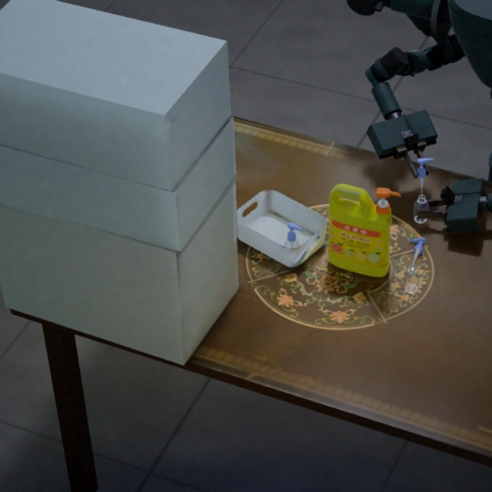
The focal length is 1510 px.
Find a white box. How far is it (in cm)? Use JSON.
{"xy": [34, 266], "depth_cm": 335.5}
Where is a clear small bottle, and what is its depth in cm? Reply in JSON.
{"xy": [412, 272], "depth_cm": 345.4}
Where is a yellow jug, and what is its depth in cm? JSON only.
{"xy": [367, 238], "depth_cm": 345.5}
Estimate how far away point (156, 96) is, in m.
2.93
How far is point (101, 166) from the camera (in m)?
3.05
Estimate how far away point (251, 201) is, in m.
3.66
